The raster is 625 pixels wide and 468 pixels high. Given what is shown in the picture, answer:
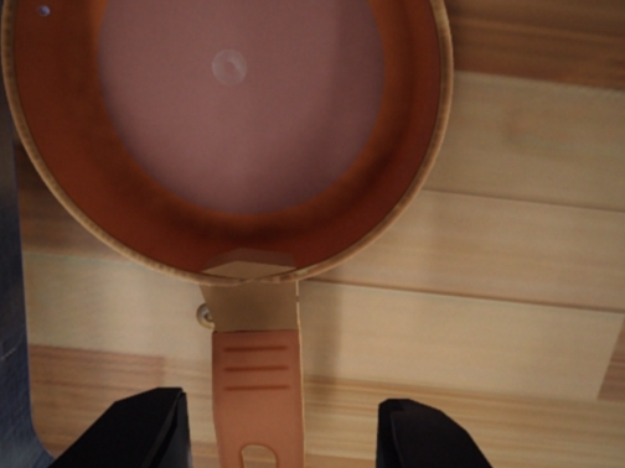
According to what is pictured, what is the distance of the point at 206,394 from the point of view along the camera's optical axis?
0.527 ft

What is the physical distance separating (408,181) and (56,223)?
95mm

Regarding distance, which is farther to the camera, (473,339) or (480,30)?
(473,339)

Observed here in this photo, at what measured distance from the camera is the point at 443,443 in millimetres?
85

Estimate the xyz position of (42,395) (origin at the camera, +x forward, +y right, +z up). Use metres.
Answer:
(0.161, -0.082, -0.049)

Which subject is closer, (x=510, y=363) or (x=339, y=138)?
(x=339, y=138)

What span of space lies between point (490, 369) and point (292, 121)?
9.4cm

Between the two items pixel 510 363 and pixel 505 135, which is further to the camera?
pixel 510 363

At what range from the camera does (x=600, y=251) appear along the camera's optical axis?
0.145 metres

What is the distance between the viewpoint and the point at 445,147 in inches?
5.36

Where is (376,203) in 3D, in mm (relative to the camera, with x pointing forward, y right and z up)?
(123, 15, 7)

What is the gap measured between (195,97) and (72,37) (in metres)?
0.031

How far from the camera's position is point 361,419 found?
6.44 inches

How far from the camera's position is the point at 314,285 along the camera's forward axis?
0.149 metres

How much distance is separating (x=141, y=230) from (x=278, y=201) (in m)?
0.035

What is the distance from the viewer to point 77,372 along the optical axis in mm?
158

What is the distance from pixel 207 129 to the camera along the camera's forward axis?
133 millimetres

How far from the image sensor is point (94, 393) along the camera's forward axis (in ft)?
0.527

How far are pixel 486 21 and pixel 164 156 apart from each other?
0.281 ft

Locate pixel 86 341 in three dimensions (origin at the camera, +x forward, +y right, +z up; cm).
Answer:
(15.5, -6.6, -3.1)
